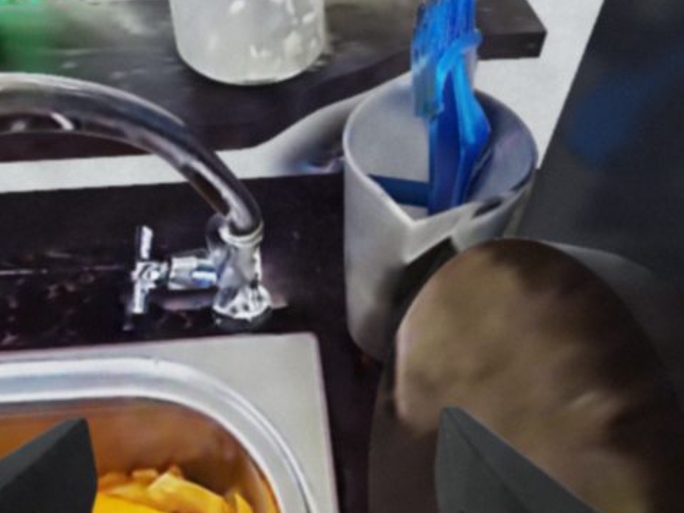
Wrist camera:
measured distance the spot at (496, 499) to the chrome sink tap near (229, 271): 0.309m
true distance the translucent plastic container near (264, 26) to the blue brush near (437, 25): 0.103m
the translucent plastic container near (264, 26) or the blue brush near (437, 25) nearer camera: The blue brush
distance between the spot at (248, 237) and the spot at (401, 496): 0.158m
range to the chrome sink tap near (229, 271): 0.365m
